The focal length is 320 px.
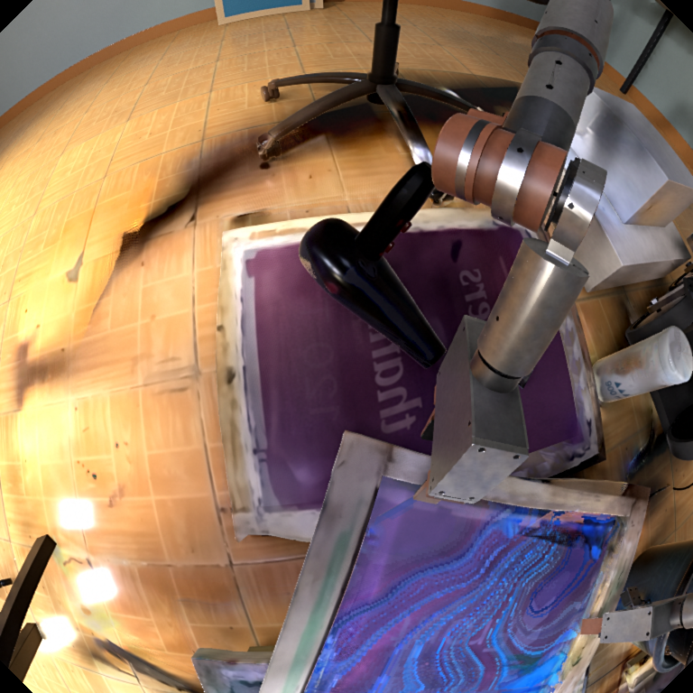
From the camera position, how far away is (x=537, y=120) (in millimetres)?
129

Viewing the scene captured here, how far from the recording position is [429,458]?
1.073 feet

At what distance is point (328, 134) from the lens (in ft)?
2.151

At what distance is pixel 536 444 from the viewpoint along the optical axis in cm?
41.3

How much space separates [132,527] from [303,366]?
0.412 m

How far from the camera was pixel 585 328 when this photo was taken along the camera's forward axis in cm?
52.5

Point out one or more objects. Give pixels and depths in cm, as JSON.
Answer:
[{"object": "white container", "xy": [616, 377], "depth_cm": 41.7}, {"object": "dark swivel chair", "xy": [382, 87], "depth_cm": 53.4}, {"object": "black hair dryer", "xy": [320, 250], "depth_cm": 39.7}]

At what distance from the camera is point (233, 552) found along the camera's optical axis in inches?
15.74

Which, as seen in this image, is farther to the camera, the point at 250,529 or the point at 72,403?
the point at 72,403

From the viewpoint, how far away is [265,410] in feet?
1.387

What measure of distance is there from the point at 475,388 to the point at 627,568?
0.455 m

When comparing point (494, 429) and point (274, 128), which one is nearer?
point (494, 429)

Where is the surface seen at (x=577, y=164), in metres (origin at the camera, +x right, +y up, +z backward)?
(0.123, 0.097, -0.120)

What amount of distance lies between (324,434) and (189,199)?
563 mm

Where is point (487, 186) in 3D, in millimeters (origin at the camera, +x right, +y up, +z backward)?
(79, 89, -153)

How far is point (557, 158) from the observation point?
0.123 m

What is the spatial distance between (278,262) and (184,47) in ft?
5.035

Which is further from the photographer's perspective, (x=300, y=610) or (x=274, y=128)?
(x=274, y=128)
